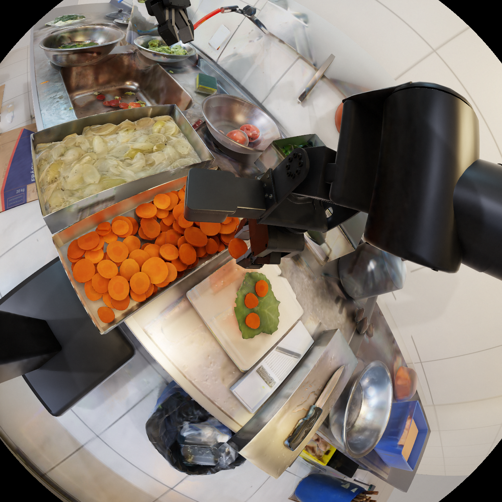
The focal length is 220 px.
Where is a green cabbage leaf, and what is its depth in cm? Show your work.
Pixel: (266, 310)
Edges: (251, 272), (262, 332)
Apparent size = sqrt((262 - 251)^2 + (332 - 272)^2) = 61 px
Actual size: about 12.4 cm
Depth = focal length * actual size / apparent size = 220 * 12.4 / 61 = 44.7 cm
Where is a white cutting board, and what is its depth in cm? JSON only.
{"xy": [223, 323], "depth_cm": 37.3}
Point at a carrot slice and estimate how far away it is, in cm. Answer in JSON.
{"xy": [117, 253], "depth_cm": 30.7}
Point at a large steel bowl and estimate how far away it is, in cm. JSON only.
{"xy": [367, 415], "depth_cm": 51.1}
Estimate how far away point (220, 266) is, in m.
0.420
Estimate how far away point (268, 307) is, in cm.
43.1
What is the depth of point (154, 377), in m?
0.923
